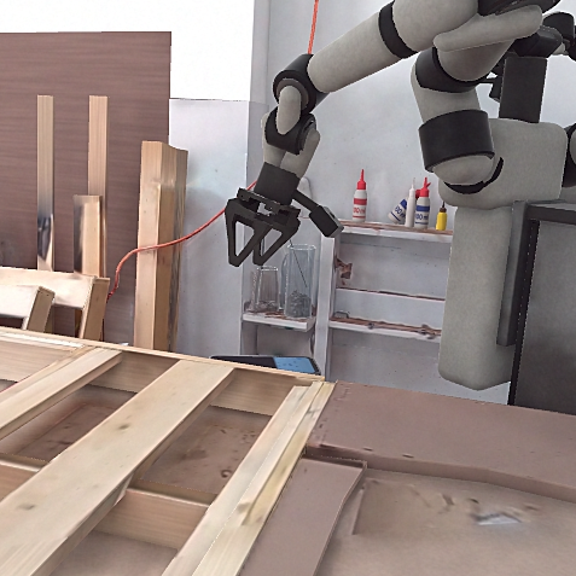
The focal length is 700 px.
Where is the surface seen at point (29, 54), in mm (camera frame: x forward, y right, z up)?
(2258, -841, 759)

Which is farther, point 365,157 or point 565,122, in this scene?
point 365,157

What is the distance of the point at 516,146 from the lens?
1021mm

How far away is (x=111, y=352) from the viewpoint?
37.45 inches

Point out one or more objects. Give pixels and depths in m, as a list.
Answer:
- clear glass container [297, 275]: 2.001 m

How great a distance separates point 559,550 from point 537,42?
2.393 feet

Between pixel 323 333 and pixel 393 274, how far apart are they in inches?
10.55

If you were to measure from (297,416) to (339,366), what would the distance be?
138.5 cm

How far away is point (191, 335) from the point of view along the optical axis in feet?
6.903

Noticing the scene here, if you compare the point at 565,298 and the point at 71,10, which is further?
the point at 71,10

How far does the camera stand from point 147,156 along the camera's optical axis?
1.863 m

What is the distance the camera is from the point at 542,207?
1013mm

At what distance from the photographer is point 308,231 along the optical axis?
2.081 m

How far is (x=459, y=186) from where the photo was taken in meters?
1.045

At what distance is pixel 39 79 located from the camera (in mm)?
2257

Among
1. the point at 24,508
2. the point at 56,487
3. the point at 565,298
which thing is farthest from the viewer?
the point at 565,298

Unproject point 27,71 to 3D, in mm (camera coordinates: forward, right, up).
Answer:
(2271, -855, 708)

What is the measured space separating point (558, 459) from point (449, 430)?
0.368ft
